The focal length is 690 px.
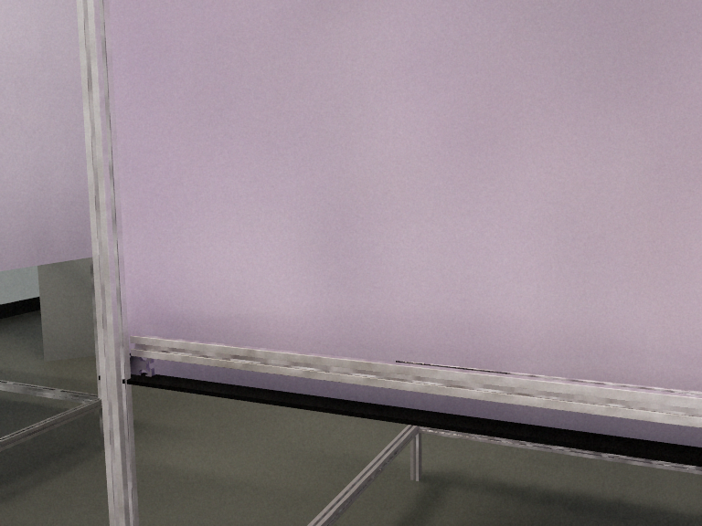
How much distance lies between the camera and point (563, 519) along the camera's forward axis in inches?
77.17

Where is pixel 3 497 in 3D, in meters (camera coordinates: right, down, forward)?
(-1.081, 0.729, 2.139)

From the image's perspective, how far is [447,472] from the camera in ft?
7.461

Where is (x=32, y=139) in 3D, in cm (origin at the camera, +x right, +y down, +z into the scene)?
(-98.7, -38.4, 213.1)

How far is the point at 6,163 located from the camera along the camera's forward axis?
6.728 feet

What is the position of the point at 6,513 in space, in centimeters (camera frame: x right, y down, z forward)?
(-101.8, 74.2, 203.4)

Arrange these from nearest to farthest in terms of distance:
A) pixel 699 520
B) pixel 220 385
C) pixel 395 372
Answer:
pixel 395 372 → pixel 220 385 → pixel 699 520

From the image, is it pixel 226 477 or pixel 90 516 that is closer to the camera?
pixel 90 516

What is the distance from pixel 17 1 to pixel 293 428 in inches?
68.64

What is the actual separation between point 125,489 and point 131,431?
3.18 inches

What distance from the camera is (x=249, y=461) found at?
7.813 feet

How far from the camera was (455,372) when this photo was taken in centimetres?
76.9

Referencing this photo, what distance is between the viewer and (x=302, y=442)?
2546mm

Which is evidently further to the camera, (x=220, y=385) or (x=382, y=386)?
(x=220, y=385)

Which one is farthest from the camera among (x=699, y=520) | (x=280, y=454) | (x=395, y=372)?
(x=280, y=454)

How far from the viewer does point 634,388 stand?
0.699 metres

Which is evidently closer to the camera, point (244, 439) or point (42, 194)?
point (42, 194)

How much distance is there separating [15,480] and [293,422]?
1.007m

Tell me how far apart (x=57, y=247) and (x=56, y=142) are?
33.9cm

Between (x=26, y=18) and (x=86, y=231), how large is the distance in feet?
2.266

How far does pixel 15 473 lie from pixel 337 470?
1084 millimetres

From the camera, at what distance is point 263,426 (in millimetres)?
2717

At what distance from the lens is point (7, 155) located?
205.3 centimetres
